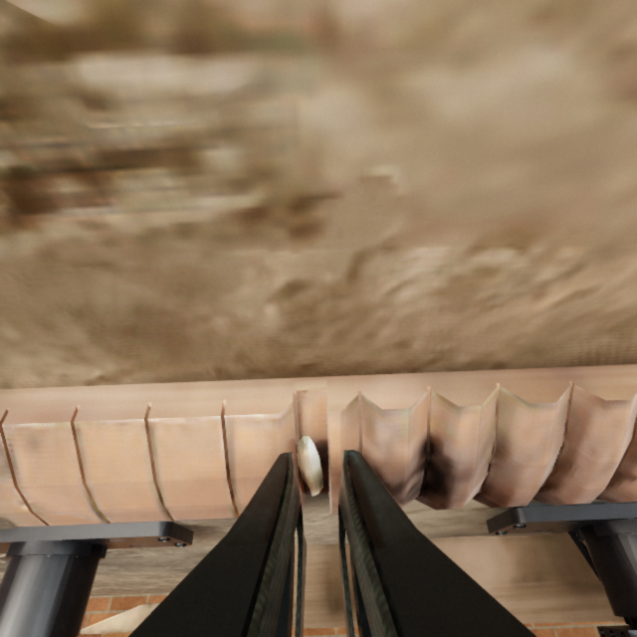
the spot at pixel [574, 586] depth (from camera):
38.6 cm.
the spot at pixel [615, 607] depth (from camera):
27.4 cm.
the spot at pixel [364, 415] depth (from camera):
10.9 cm.
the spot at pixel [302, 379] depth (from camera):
11.2 cm.
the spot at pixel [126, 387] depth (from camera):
11.1 cm.
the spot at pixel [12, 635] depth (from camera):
24.8 cm.
